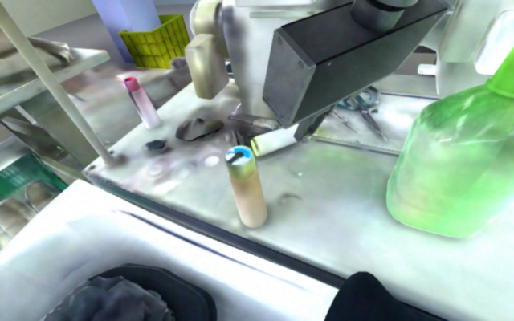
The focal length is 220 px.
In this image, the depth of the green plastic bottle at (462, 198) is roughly 21.7 centimeters.
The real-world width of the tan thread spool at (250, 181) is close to 3.3 centimeters.
